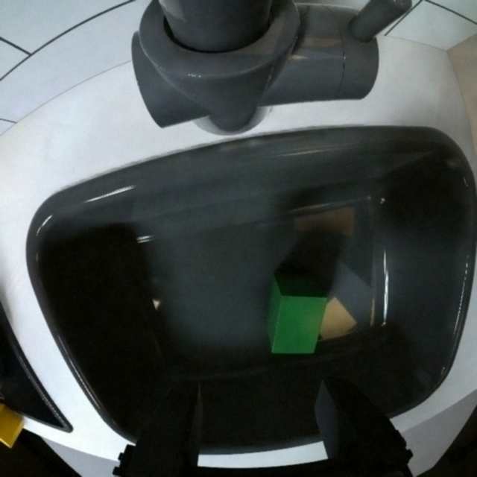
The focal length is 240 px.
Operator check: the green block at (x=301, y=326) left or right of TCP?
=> right
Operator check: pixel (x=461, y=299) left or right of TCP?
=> right
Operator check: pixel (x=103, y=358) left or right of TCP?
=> left
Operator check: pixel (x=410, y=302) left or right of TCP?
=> right
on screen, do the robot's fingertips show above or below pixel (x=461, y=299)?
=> below
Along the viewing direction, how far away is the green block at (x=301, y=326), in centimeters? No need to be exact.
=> ~13 cm
